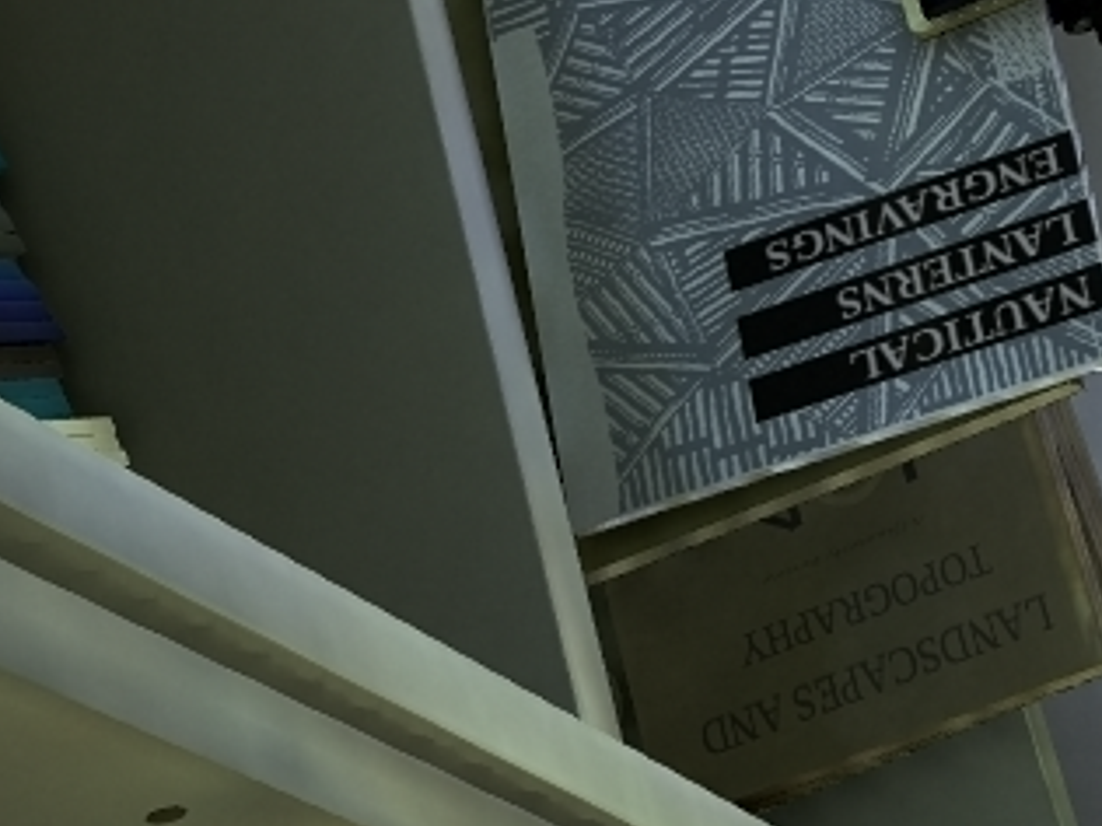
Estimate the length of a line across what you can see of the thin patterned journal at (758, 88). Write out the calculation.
Physical size: about 17.4 cm
Edges: (507, 149), (1048, 18)
Size in pixels = sqrt((1048 - 507)^2 + (149 - 18)^2) = 557 px
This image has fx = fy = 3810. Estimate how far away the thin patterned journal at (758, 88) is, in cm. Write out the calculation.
Distance = focal length * physical size / size in pixels = 3810 * 17.4 / 557 = 119.0 cm
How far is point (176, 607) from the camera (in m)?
0.594
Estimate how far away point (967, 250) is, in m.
1.095
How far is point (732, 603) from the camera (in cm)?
124.4
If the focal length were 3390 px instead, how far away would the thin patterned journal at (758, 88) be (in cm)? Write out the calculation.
Distance = focal length * physical size / size in pixels = 3390 * 17.4 / 557 = 105.9 cm
